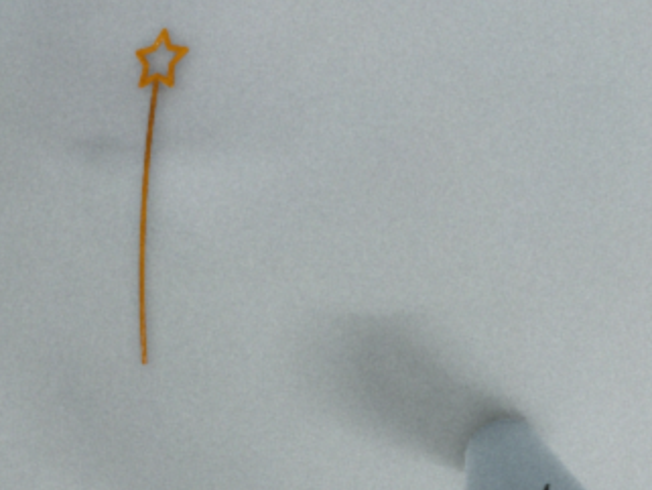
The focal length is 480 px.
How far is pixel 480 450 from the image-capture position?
10.11 inches

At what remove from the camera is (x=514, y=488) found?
0.189 metres

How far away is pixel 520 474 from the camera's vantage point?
20.1 centimetres

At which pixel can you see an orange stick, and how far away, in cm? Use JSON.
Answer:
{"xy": [181, 53], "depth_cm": 31.2}

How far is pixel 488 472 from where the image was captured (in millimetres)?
221

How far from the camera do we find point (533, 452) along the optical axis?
225mm

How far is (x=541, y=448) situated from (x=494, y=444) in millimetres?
28

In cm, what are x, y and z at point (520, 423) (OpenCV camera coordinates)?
(12.0, 11.9, 27.6)

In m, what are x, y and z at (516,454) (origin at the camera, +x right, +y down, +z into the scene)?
(0.096, 0.116, 0.226)

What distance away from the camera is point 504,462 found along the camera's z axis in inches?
8.72

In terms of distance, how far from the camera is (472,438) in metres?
0.289

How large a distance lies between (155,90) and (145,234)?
0.102 m

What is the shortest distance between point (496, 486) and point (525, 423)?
9.1 centimetres

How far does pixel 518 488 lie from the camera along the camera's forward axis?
18.8 cm
